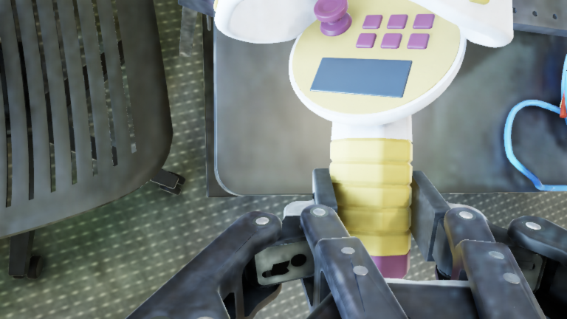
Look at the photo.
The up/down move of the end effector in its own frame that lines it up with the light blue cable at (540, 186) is 7.9 cm down.
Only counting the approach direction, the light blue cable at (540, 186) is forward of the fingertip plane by 16.9 cm.
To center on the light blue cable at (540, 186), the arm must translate right.
